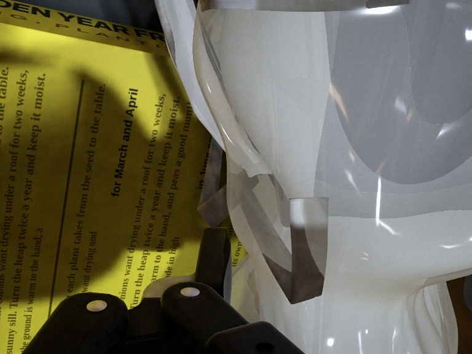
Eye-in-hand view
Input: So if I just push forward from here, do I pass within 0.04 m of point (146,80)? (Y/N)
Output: N
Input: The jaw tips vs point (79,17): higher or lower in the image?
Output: lower
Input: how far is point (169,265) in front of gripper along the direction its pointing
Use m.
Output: 0.015 m
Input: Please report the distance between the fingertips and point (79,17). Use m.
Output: 0.109 m
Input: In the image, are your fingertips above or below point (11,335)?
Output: above
